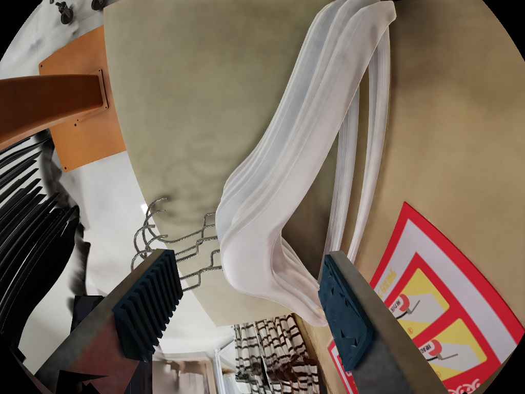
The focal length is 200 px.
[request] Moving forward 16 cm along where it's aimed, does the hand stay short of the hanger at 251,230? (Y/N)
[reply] N
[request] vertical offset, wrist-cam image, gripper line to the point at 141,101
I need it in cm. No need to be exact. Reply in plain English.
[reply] Moving 11 cm up aligns it.
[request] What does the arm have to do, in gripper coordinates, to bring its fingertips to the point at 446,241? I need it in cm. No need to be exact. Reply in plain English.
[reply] Move 21 cm right, 3 cm down and 7 cm forward.
